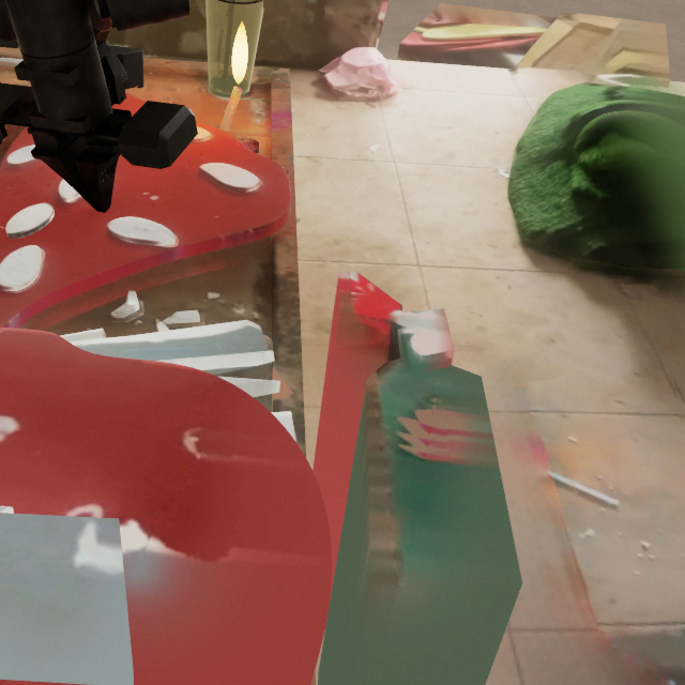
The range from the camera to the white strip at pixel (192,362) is 0.675 m.
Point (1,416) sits 0.558 m from the camera.
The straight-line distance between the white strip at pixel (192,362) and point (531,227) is 1.407 m.
